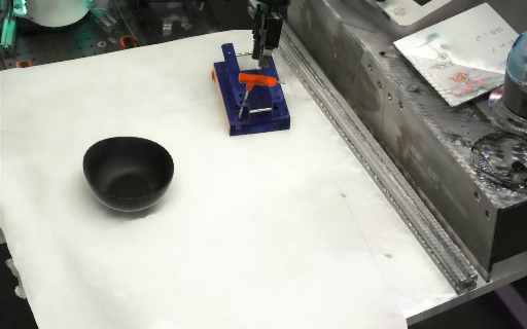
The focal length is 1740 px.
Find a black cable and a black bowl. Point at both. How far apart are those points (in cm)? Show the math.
Black cable: pixel (516, 165), depth ~ 310.7 cm
Black bowl: pixel (112, 168), depth ~ 335.5 cm
Offset across the image ~ 74.0 cm
Depth offset = 335.5 - 310.7 = 24.8 cm
Distance = sqrt(offset across the image**2 + depth offset**2) = sqrt(74.0**2 + 24.8**2) = 78.0 cm
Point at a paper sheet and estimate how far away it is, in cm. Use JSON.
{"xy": [455, 61], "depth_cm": 328.5}
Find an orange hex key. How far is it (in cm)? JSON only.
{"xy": [262, 80], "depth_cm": 335.0}
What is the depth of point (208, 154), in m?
3.41
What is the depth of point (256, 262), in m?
3.21
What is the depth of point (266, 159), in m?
3.40
